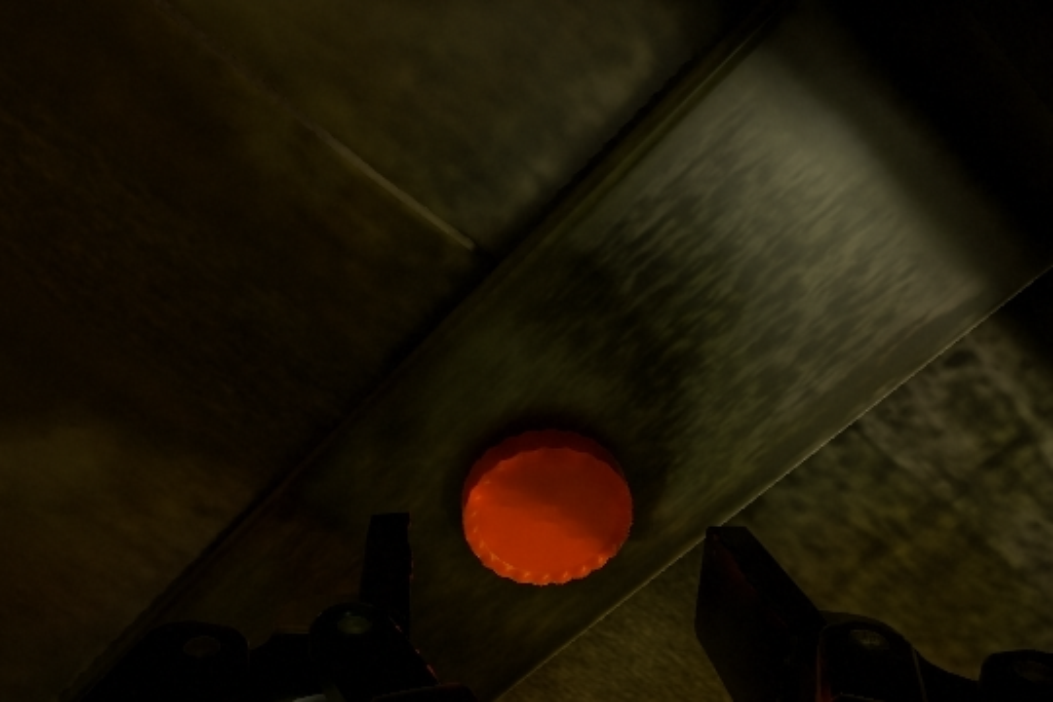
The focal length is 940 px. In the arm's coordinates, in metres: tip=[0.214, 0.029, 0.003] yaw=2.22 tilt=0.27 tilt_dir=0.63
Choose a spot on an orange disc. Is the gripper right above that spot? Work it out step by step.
Orange disc: at (562, 480)
Going straight down, the gripper lands at: (546, 532)
Gap right in the image ≈ 0.002 m
Gap up in the image ≈ 0.012 m
Image right, in the arm's axes = (cos(yaw), sin(yaw)) = (cos(2.22), sin(2.22)) = (-0.605, 0.797)
Image up, in the arm's axes = (-sin(yaw), cos(yaw)) = (-0.797, -0.605)
Move = gap right · image right + gap up · image up = 0.002 · (-0.605, 0.797) + 0.012 · (-0.797, -0.605) = (-0.011, -0.006) m
Target = tip + move = (0.214, 0.029) + (-0.011, -0.006) = (0.203, 0.023) m
Length of the move = √((-0.011)² + (-0.006)²) = 0.013 m
Lined up (within 0.02 m)? 0.013 < 0.02, so yes
